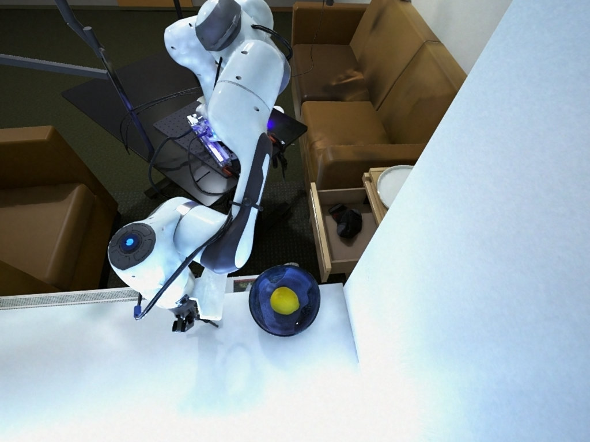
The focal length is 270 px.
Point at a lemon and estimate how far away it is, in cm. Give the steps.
Location: (280, 302)
Edge pixels: (274, 291), (294, 311)
Size in the image = sqrt((294 - 274)**2 + (311 - 291)**2) = 28 px
True size ~ 7.1 cm
Distance from the camera = focal length * true size / size in the image = 270 * 7.1 / 28 = 68.5 cm
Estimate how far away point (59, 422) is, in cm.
58.9
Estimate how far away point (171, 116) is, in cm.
119.2
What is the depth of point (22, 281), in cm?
96.7
